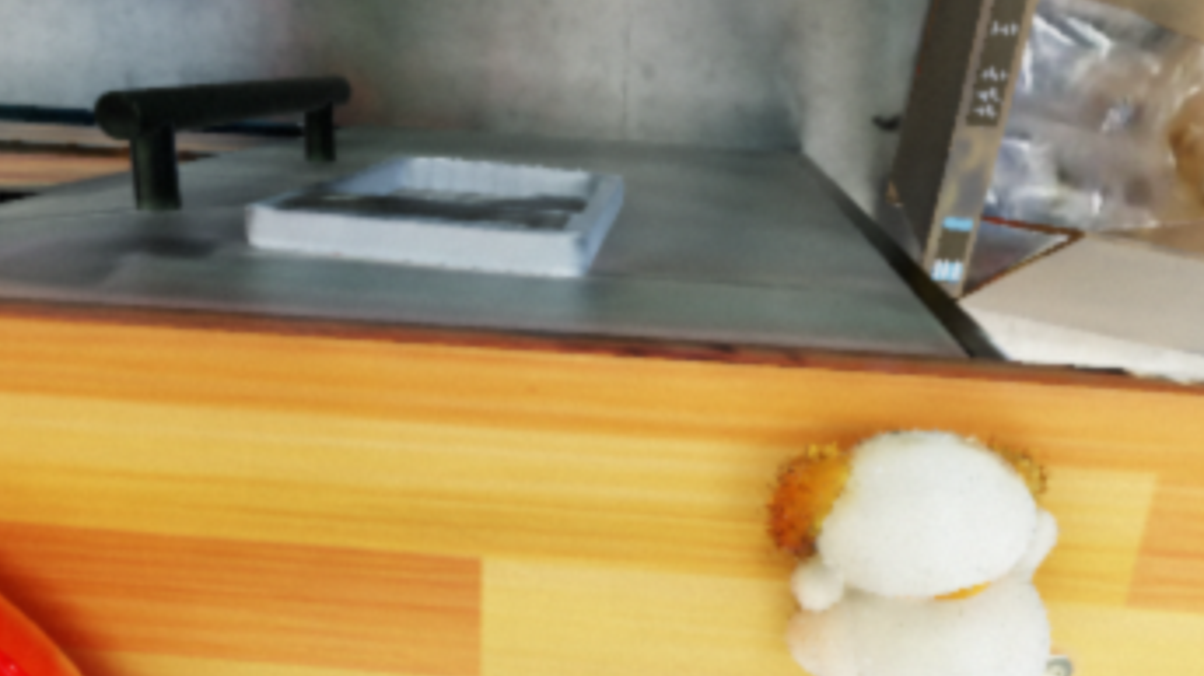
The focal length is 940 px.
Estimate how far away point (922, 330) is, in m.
0.262
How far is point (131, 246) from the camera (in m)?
0.294
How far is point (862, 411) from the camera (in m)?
0.183
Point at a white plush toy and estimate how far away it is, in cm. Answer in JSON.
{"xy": [936, 565], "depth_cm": 15.2}
